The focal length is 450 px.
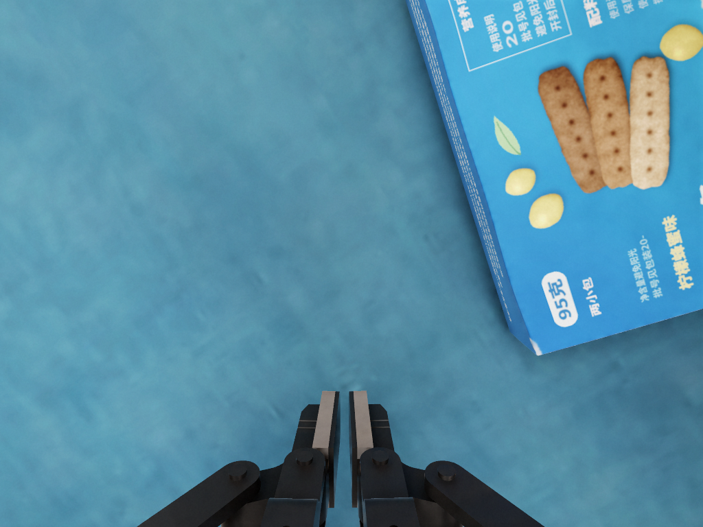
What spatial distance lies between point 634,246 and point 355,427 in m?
0.127

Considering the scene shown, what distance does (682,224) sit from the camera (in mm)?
174

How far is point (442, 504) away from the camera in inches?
4.75

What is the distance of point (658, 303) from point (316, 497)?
15.0 centimetres

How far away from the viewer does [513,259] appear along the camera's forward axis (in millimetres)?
180

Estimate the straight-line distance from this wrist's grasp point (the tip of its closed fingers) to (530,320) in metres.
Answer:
0.084

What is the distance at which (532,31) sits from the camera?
0.551 ft

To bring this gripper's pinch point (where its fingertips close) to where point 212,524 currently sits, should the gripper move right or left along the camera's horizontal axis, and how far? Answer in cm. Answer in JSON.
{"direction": "left", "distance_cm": 3.2}

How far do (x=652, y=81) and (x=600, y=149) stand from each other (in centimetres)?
3.0

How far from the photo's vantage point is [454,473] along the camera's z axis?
12.5cm

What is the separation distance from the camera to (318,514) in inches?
4.56

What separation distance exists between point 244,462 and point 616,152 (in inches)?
6.68

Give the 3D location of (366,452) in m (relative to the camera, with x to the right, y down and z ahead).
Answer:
(0.004, 0.057, 0.136)

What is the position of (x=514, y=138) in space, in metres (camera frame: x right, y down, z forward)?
(0.062, -0.048, 0.174)

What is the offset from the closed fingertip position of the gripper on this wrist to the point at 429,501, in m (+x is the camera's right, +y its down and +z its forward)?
(0.024, 0.005, -0.047)

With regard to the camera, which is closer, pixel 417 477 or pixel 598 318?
pixel 417 477

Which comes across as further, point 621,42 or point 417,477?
point 621,42

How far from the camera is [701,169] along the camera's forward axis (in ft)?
0.563

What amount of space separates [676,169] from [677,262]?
0.118 feet

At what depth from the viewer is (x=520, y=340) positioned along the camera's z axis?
0.664 ft

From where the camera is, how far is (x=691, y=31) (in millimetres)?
166

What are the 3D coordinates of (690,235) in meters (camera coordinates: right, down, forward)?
(0.130, -0.011, 0.175)

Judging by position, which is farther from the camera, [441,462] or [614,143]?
[614,143]
